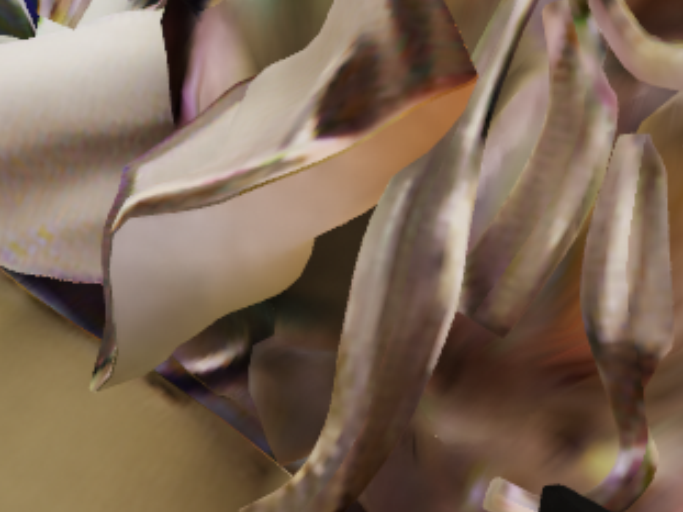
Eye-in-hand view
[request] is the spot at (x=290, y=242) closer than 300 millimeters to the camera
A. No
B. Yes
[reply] B
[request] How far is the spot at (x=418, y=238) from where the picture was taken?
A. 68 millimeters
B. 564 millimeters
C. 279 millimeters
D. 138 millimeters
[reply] D
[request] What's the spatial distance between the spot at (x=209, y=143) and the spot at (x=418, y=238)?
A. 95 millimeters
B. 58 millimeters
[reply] A
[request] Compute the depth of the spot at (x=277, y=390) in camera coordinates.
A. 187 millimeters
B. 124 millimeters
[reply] A
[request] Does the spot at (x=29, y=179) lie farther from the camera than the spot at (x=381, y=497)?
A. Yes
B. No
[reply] A
